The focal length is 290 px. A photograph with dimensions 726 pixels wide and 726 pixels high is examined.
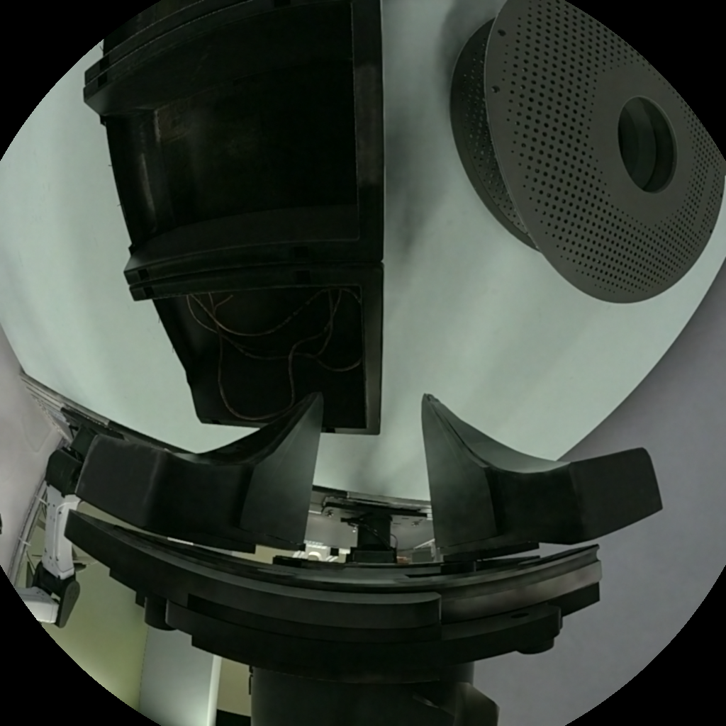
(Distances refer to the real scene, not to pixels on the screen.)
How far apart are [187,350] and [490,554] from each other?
261mm

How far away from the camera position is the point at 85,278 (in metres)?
0.195

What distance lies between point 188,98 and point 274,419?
0.236 meters

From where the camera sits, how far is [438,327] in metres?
0.229

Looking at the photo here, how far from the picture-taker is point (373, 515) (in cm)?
46.5

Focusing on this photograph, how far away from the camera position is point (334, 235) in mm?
113

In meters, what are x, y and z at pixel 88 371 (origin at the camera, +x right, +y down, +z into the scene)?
(-0.419, 0.014, 0.295)

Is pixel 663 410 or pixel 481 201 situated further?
pixel 663 410

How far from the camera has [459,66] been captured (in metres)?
0.096

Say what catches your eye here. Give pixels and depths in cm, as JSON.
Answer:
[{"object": "thin brown cables", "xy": [354, 293], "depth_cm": 19.2}]

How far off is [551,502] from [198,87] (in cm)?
24.0

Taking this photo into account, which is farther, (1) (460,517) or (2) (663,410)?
(2) (663,410)

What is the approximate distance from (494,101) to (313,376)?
212 mm

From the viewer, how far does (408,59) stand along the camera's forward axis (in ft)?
0.321

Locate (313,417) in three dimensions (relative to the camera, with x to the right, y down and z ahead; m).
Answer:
(-0.023, 0.025, 0.127)

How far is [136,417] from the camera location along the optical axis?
359 millimetres

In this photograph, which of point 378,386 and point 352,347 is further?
point 352,347

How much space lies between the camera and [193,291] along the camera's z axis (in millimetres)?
122
